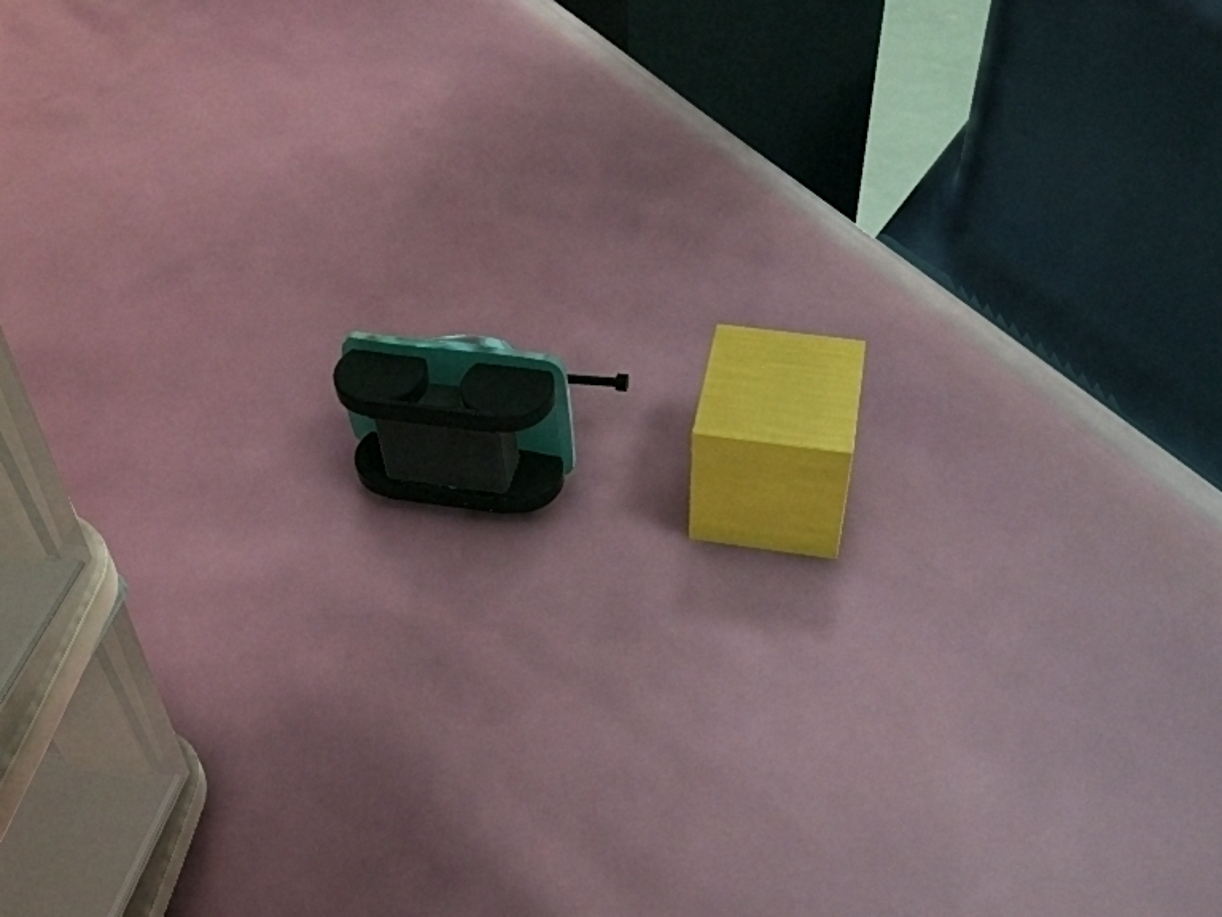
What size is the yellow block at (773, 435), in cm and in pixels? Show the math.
Real size ≈ 4.7 cm
Edges: (758, 547), (787, 333)
Size in the image = √((787 − 758)² + (547 − 333)²) = 216 px
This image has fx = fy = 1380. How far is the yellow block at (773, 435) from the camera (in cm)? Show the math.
Distance = focal length × real size ÷ size in the image = 1380 × 4.7 ÷ 216 = 30.0 cm
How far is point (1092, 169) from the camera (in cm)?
54.4
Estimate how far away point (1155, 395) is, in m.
0.56
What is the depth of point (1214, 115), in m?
0.49
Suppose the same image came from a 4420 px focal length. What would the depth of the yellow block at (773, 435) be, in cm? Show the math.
Distance = focal length × real size ÷ size in the image = 4420 × 4.7 ÷ 216 = 96.2 cm
